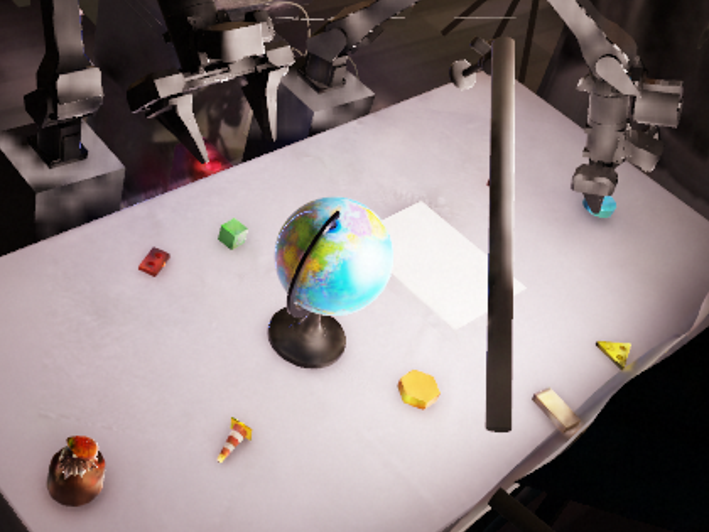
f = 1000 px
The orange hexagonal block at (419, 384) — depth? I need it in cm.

124 centimeters

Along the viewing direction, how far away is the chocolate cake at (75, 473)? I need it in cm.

97 centimeters

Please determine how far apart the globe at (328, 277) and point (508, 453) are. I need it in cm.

32 centimeters

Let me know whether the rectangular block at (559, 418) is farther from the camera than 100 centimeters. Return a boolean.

True

